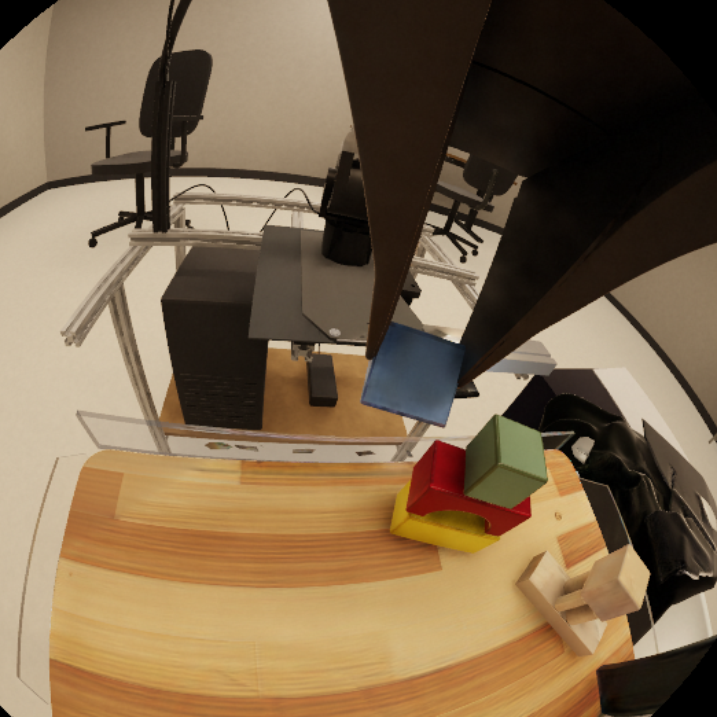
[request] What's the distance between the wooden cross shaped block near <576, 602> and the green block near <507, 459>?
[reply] About 12.3 centimeters.
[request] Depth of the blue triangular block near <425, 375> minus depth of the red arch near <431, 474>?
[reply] About -3.8 centimeters.
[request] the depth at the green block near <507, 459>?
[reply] About 11.8 centimeters.
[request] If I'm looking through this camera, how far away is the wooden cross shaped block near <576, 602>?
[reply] About 12.0 centimeters.
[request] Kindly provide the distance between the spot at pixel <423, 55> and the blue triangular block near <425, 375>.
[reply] About 8.6 centimeters.
